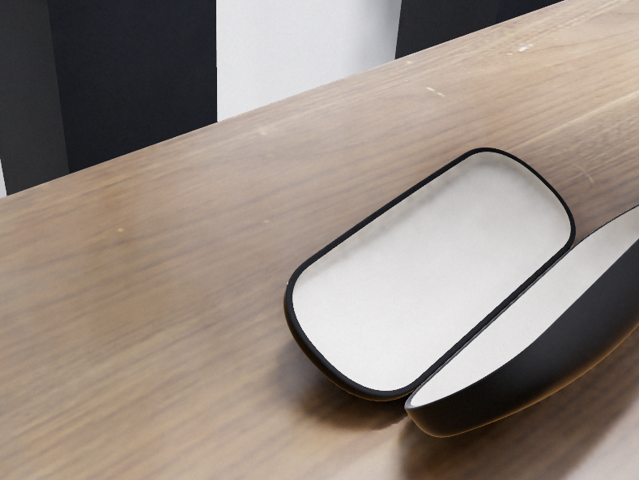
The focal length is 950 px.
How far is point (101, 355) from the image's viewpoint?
36.1cm

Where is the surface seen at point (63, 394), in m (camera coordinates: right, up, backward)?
(-0.093, -0.056, -0.345)

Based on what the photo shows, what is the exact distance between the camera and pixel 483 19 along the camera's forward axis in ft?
3.34

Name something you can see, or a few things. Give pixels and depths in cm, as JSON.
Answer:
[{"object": "glasses case", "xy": [432, 301], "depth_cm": 38.6}]

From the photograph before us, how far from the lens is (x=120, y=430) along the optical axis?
33.4 centimetres

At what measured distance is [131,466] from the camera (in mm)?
322

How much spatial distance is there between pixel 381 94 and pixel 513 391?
0.28 m

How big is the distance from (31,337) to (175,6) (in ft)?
1.36

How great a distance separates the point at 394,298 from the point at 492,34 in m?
0.28

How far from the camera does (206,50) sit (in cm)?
76.5

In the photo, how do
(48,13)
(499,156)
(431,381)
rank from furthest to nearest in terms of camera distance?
(48,13)
(499,156)
(431,381)

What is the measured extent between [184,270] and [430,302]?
4.14 inches

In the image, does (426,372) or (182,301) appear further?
(182,301)

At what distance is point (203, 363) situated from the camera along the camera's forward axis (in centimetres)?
36.1

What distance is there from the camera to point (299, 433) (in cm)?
33.7

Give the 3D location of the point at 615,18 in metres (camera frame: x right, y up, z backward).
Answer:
(0.199, 0.149, -0.632)

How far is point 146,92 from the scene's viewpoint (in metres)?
0.75

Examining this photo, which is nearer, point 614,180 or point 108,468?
point 108,468
